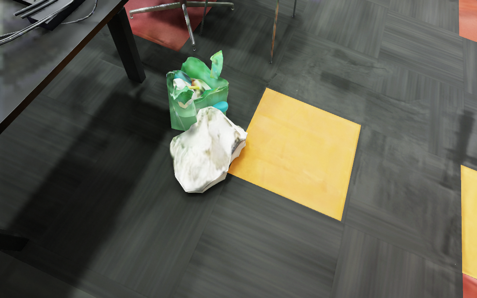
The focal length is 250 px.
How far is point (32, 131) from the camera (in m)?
1.246
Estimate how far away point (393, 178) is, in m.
1.361
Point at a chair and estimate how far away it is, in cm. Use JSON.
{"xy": [270, 60], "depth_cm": 159.7}
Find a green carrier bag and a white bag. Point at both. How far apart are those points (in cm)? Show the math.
Green carrier bag: pixel (211, 88), depth ≈ 125.2 cm
White bag: pixel (193, 163), depth ≈ 114.8 cm
Difference in the image plane ≈ 37.5 cm
Depth difference = 125.2 - 114.8 = 10.4 cm
Straight-line distance = √(difference in the image plane² + depth difference²) = √(37.5² + 10.4²) = 38.9 cm
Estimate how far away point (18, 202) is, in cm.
109.9
